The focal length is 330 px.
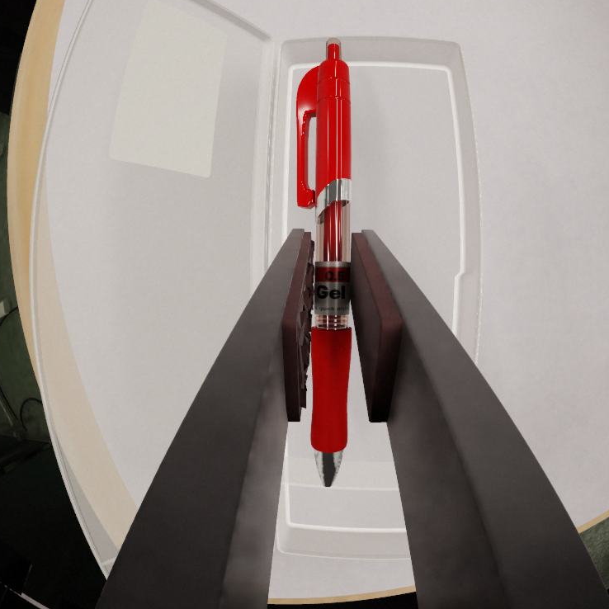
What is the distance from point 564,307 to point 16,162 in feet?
1.160

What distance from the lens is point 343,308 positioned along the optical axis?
0.300ft

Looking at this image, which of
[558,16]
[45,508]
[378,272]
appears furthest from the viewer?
[45,508]

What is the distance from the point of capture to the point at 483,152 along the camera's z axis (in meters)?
0.107

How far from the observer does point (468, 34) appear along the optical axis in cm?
10.1

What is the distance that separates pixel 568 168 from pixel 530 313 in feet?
0.217

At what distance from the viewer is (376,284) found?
2.20 inches

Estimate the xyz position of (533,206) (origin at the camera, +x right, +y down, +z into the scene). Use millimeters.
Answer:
(91, -38, 106)

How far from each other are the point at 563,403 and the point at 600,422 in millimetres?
31

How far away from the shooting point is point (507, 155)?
0.347ft

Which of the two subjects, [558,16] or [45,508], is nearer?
[558,16]

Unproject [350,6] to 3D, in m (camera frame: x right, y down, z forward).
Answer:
(0.019, -0.137, 0.108)

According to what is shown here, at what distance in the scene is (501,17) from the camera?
0.096 meters

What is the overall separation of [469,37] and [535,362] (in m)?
0.146

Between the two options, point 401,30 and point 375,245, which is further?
point 401,30

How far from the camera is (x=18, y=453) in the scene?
90.2 cm

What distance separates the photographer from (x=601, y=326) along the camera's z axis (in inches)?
4.11
